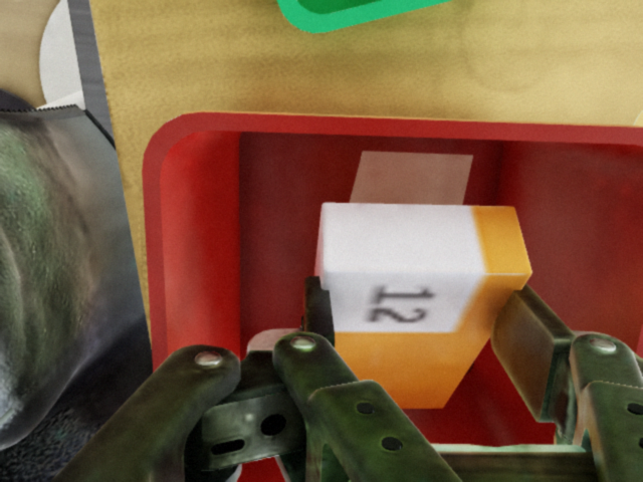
Measured from the camera, the surface at column 103, row 284 is 0.39 metres away.
The surface at column 542, row 169 appears at a camera distance of 0.20 metres.
Depth-wise, of the surface at column 440, row 355 and the surface at column 54, row 172, the nearer is the surface at column 440, row 355.
In camera coordinates, the surface at column 600, row 151 has a depth of 0.17 metres.
From the camera's viewpoint, the closer of the surface at column 151, row 272 and the surface at column 630, row 1 is the surface at column 151, row 272.
Between the surface at column 630, row 1 and the surface at column 103, row 284, the distance is 0.33 metres.
